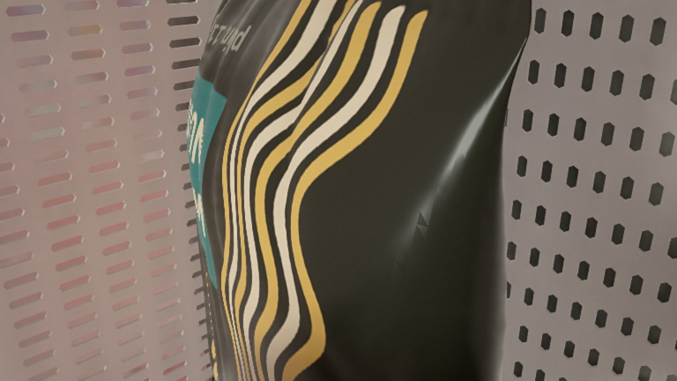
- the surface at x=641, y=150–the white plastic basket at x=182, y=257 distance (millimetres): 163
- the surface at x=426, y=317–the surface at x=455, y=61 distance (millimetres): 34
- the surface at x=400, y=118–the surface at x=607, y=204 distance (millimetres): 115
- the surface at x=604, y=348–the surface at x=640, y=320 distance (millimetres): 15
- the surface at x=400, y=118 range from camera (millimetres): 80
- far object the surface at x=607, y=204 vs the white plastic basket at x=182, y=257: white plastic basket at x=182, y=257
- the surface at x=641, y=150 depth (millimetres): 163
